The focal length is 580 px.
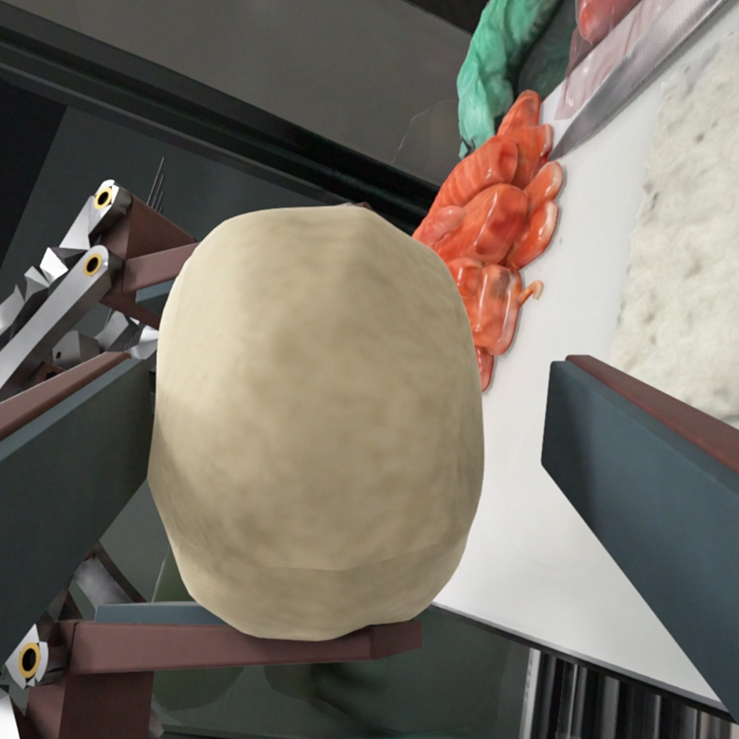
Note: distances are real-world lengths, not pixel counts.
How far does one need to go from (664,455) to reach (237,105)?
1126 millimetres

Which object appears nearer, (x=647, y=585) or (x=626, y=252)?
(x=647, y=585)

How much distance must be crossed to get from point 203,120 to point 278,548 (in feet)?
3.657

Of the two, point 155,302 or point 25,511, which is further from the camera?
point 155,302

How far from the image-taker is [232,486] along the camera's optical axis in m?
0.074

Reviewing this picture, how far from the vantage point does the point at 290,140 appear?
107.0cm

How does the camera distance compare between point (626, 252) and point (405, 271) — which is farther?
point (626, 252)

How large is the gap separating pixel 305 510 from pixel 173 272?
0.078 meters

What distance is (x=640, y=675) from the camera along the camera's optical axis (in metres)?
0.234

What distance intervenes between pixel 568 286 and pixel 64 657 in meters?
0.330

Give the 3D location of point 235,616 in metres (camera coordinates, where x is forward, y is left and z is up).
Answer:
(0.084, 0.019, -0.036)

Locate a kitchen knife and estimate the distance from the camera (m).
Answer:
(695, 3), 0.318 m

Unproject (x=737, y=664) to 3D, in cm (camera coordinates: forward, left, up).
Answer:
(5.1, -3.3, -2.6)

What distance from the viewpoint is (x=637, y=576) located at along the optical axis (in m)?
0.069

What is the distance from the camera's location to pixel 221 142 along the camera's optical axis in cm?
102.4

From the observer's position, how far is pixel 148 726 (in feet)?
0.404

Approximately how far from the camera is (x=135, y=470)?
9.2 centimetres

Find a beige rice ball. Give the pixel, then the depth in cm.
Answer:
[327,331], 7.8 cm

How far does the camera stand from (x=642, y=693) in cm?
108.4

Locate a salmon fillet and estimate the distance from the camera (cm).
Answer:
(492,211), 41.1 cm
